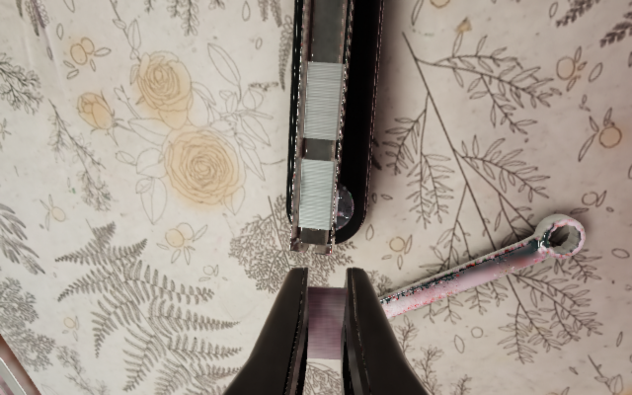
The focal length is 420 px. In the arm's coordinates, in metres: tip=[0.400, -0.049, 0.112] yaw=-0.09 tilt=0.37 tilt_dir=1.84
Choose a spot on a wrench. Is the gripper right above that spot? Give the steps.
Wrench: at (516, 261)
Spot straight below the gripper: (353, 183)
Gap right in the image: about 0.074 m
Gap up in the image: about -0.028 m
Image right, in the arm's axes = (cos(yaw), sin(yaw)) = (cos(-0.09), sin(-0.09)) = (0.996, -0.090)
Image up, in the arm's axes = (-sin(yaw), cos(yaw)) = (0.090, 0.996)
Move = gap right * image right + gap up * image up = 0.074 * (0.996, -0.090) + (-0.028) * (0.090, 0.996) = (0.071, -0.035) m
Goal = tip + move = (0.400, -0.049) + (0.071, -0.035) = (0.471, -0.084) m
Distance to move = sqrt(0.071^2 + (-0.035)^2) = 0.079 m
Lined up (within 0.02 m)? 0.079 >= 0.02, so no
